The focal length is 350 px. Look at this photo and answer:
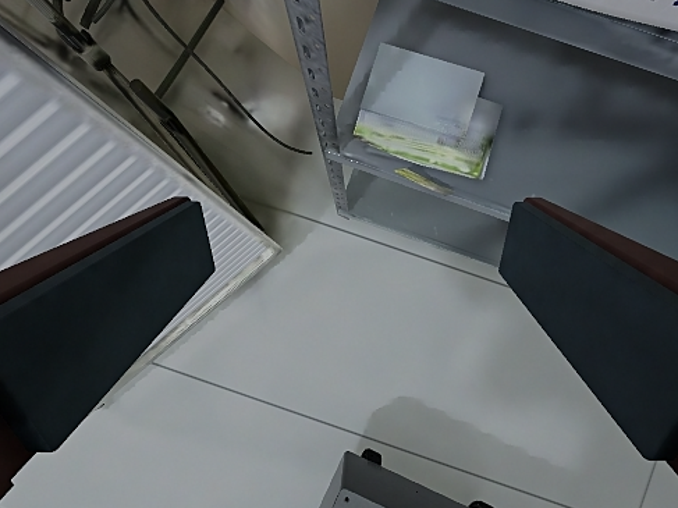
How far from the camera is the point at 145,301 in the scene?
0.221ft

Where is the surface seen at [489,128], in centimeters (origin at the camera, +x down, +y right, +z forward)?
(-21.0, 27.5, 65.4)

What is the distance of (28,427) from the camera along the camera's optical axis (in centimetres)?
4.3

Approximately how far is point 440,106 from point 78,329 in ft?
2.286

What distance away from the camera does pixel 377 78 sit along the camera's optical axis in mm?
676

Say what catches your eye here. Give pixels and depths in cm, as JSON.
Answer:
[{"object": "thin pale rectangular slab", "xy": [454, 85], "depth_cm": 66.5}]

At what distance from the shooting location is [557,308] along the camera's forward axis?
0.063 metres

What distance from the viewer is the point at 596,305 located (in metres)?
0.052

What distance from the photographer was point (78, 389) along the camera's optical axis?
0.050 m

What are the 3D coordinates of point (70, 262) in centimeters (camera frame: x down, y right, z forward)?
(0.3, -4.0, 5.6)

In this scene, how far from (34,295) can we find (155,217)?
0.034 metres

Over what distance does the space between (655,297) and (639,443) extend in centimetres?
2.0

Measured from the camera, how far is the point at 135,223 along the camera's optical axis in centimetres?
7.3

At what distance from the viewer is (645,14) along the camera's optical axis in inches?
9.85
